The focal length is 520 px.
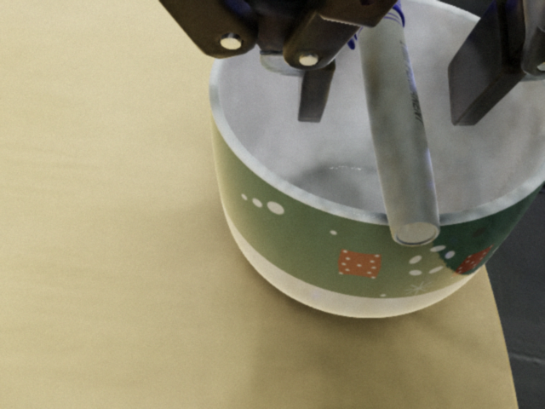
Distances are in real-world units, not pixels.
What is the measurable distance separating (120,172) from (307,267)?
0.448 ft

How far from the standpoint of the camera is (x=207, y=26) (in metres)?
0.11

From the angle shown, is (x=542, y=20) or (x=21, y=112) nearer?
(x=542, y=20)

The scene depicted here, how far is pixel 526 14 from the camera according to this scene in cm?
11.5

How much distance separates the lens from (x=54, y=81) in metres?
0.31

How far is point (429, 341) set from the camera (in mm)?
213

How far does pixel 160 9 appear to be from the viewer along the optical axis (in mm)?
357

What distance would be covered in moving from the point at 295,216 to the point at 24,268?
14.3cm

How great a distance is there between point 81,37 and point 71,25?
0.02m

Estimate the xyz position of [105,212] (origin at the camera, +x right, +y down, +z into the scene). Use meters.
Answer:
(-0.081, 0.004, 0.249)

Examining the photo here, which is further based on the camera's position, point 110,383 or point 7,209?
point 7,209

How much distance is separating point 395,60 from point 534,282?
1.06 m

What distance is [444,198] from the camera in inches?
9.35

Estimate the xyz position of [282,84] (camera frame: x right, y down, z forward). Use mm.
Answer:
(4, -54, 232)

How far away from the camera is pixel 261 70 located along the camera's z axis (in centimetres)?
21.7

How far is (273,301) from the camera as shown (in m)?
0.22

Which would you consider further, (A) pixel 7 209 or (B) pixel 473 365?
(A) pixel 7 209

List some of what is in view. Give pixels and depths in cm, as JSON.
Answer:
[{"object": "marker", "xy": [380, 83], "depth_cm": 15.3}]
